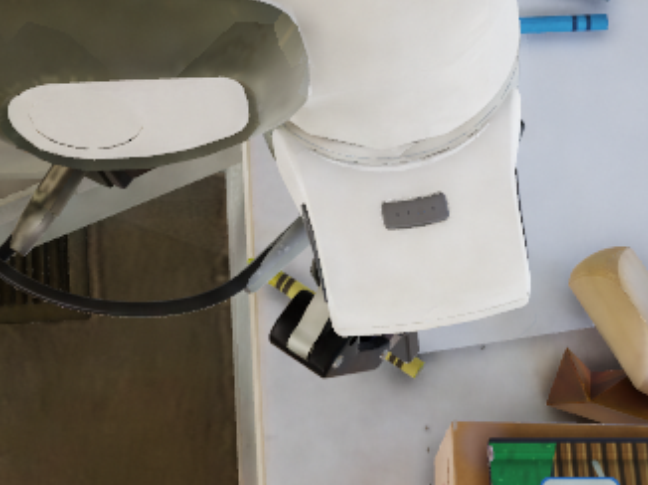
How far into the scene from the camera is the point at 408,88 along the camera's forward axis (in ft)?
1.97

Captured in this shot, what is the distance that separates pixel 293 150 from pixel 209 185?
147.8 centimetres

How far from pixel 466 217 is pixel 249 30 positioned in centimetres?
11.3

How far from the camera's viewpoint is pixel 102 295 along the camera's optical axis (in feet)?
6.74

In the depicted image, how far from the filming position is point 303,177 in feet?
2.08

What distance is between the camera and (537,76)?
37.11 inches

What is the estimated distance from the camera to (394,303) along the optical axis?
62.6cm

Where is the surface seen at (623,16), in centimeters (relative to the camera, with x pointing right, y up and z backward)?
(14.2, 10.7, -95.8)

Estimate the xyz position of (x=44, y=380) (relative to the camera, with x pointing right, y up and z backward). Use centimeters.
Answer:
(-28.0, -13.9, -201.4)

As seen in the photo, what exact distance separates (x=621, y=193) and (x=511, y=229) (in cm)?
30.2

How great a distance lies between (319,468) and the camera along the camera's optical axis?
2.832 feet

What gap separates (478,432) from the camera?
2.673ft

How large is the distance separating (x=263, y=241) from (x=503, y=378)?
123 millimetres

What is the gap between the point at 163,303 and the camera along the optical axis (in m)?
0.66

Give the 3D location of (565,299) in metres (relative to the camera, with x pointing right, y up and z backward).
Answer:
(0.107, -0.025, -0.898)

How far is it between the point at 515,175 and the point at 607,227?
284mm

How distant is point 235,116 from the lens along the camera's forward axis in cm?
57.7

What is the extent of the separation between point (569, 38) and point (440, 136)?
0.34 m
